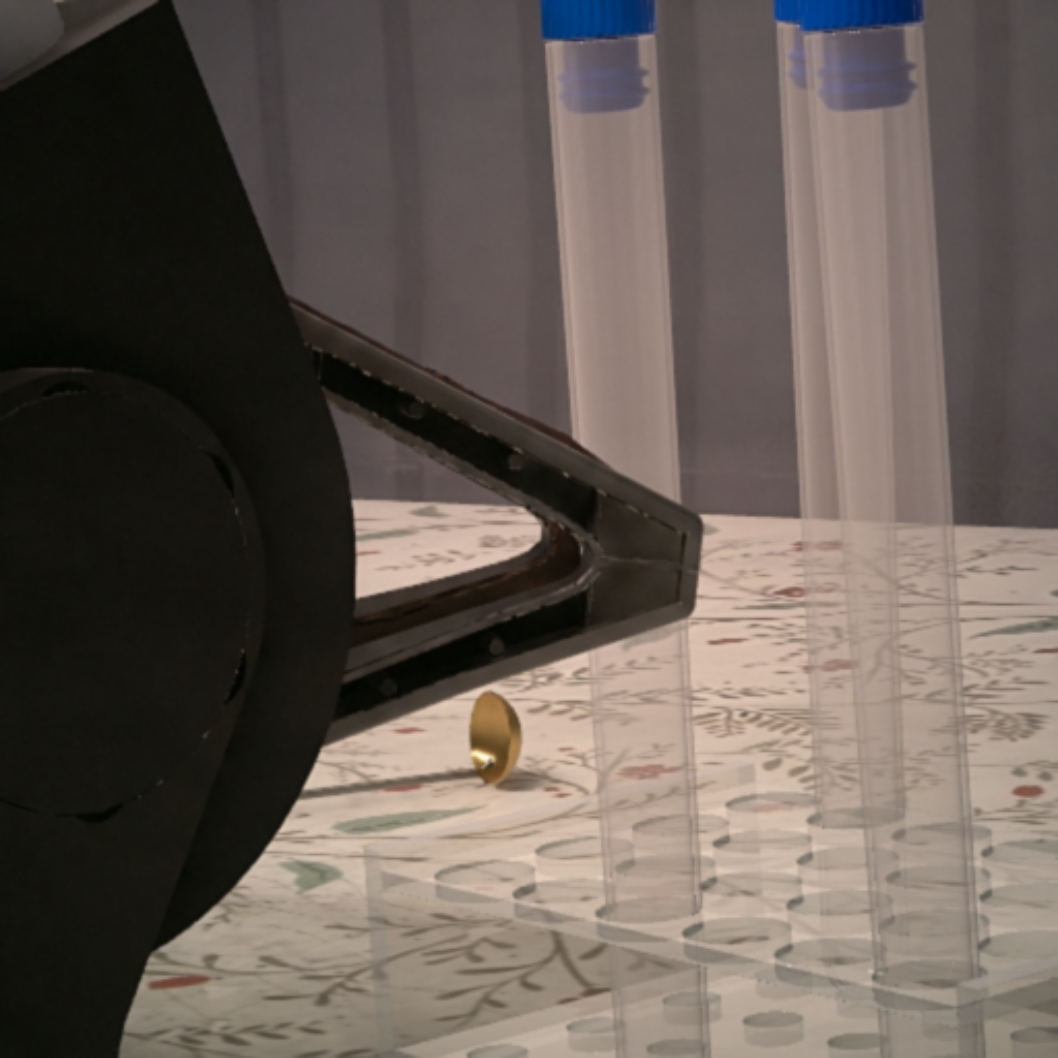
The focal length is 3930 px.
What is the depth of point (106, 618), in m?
0.296
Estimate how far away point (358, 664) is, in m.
0.519
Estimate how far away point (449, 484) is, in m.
1.292
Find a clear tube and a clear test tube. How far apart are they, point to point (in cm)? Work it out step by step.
Clear tube: at (904, 443), depth ≈ 49.6 cm
Clear test tube: at (620, 393), depth ≈ 53.7 cm
Offset in the image plane ≈ 3.6 cm
Depth offset = 53.7 - 49.6 = 4.1 cm
Straight-line distance = √(offset in the image plane² + depth offset²) = √(3.6² + 4.1²) = 5.5 cm
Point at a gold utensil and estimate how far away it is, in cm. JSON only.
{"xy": [505, 751], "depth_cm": 81.7}
